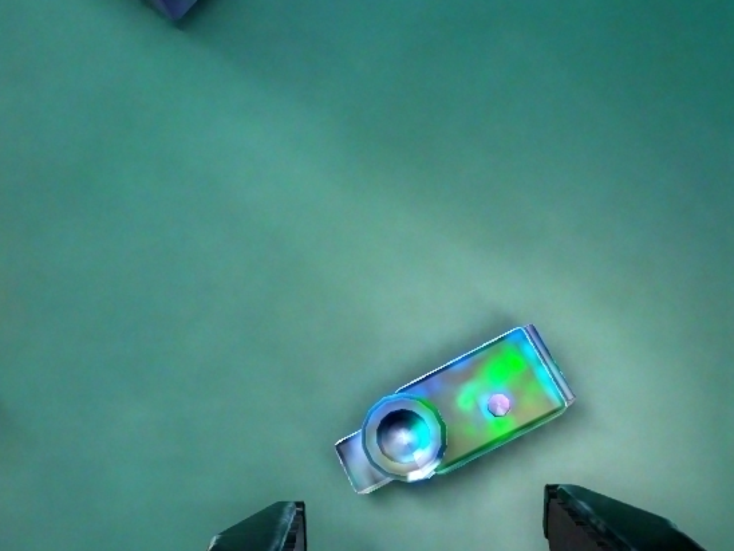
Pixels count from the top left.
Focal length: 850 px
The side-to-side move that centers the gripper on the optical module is 0.5 cm right.
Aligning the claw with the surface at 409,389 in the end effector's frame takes 0.0 cm left and 0.5 cm up.
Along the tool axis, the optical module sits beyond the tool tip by 1.9 cm.
